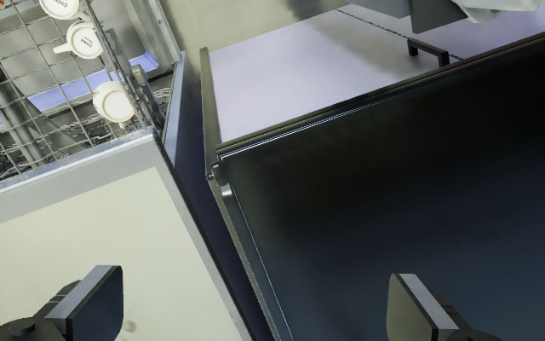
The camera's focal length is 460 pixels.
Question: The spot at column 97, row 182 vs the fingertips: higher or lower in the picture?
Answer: Higher.

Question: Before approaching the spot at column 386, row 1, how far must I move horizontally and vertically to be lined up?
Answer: 11.0 centimeters right / 14.6 centimeters up.

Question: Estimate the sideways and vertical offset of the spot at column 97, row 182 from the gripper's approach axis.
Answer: 20.1 centimeters left / 4.1 centimeters down.

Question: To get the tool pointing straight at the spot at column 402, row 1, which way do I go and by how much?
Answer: 11.8 centimeters right / 14.1 centimeters up.

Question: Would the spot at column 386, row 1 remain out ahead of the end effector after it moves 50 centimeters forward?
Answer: No.

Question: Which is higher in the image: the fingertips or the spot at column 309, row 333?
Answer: The fingertips.

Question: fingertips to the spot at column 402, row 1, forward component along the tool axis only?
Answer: ~26.0 centimeters.

